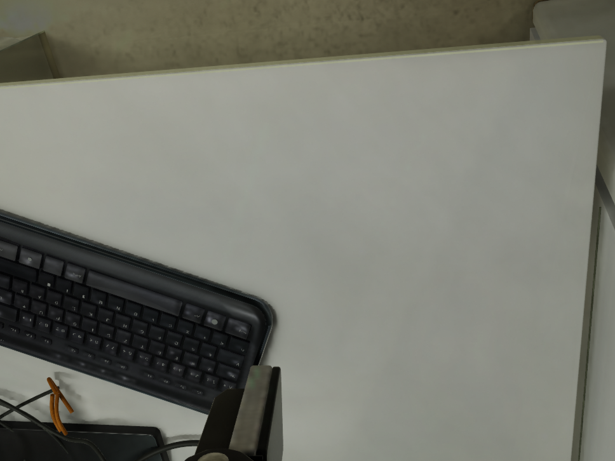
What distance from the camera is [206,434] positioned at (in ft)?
0.411

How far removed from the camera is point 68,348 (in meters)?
0.725

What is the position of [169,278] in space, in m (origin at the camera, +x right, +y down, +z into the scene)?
(-0.140, 0.049, 0.673)

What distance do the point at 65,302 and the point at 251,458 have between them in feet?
2.095

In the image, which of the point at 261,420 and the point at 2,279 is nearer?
the point at 261,420

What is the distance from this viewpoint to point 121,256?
2.210ft

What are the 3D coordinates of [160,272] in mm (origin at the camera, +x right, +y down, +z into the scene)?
(-149, 42, 673)

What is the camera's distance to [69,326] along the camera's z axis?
71.4 centimetres

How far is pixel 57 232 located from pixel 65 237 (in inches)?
0.44

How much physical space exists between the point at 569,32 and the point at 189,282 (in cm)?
64.4

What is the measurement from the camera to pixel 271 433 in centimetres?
12.2

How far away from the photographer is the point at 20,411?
0.801m

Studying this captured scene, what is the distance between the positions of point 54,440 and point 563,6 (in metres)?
0.985

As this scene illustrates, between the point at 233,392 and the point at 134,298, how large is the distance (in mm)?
566

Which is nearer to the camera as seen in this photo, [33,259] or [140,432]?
[33,259]

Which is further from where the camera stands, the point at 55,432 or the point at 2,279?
the point at 55,432

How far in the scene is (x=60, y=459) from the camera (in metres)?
0.847

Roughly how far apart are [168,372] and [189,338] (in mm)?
55

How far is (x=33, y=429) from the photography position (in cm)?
82.8

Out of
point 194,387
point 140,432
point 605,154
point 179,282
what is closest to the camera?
point 605,154

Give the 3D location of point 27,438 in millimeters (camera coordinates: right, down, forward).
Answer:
(-354, 263, 839)

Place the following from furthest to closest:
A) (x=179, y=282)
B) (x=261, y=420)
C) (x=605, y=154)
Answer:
(x=179, y=282), (x=605, y=154), (x=261, y=420)

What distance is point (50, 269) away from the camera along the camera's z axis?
684 mm
